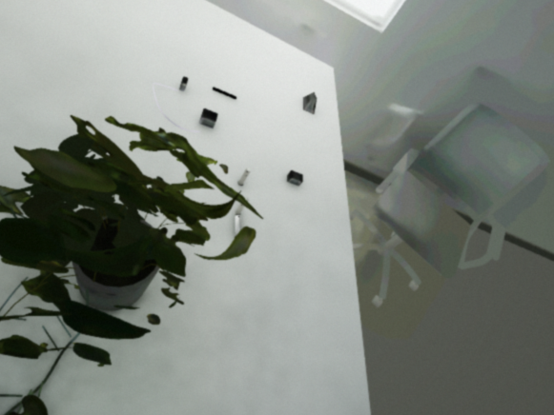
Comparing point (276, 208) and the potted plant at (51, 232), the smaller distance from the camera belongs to the potted plant at (51, 232).
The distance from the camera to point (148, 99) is 0.929m.
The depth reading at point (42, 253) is 0.357m.
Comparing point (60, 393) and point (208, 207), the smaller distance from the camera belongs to point (208, 207).
